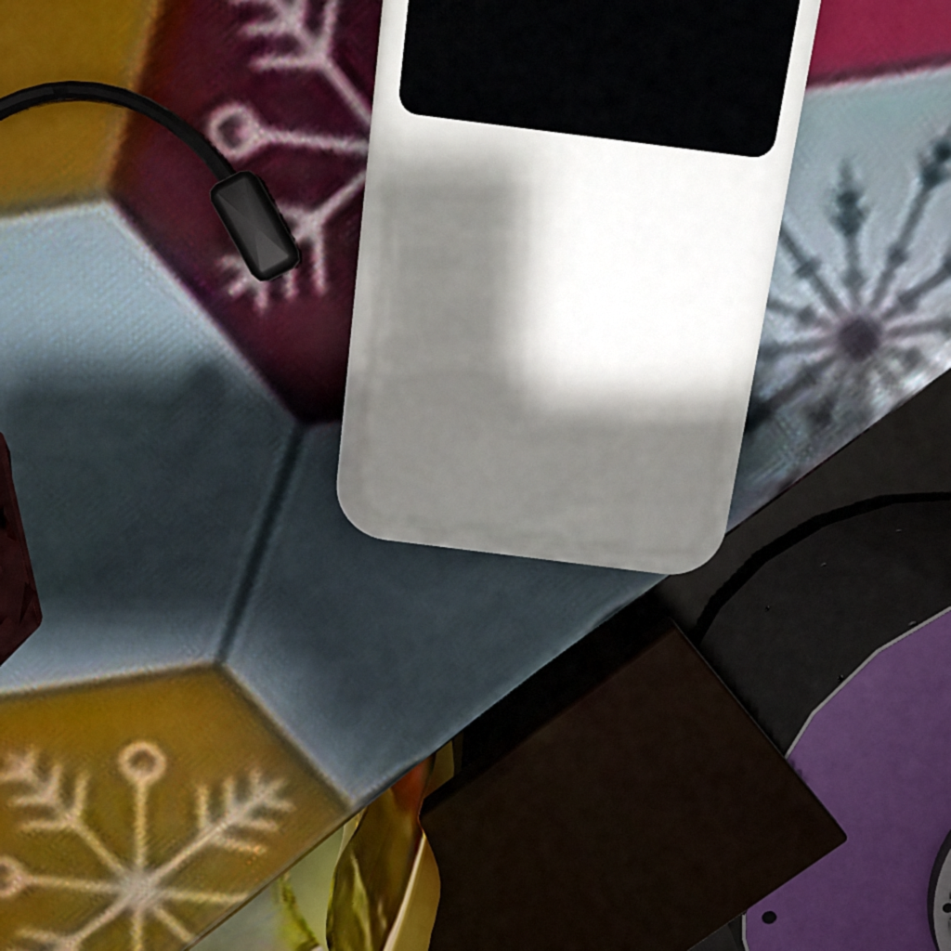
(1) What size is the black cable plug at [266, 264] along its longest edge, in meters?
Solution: 0.020
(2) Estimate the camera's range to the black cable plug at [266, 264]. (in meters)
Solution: 0.151
